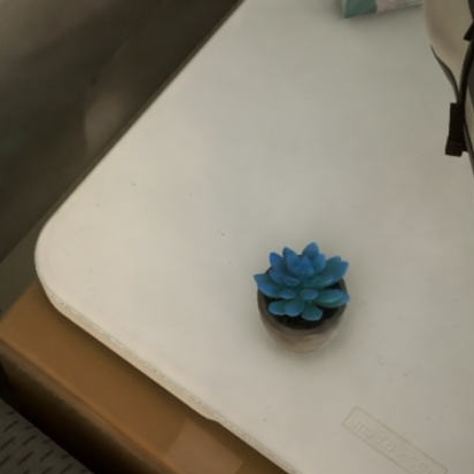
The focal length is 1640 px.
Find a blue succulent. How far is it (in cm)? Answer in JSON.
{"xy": [308, 282], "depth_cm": 108.5}
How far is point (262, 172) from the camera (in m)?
1.20
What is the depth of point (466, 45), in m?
0.65
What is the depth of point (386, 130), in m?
1.21
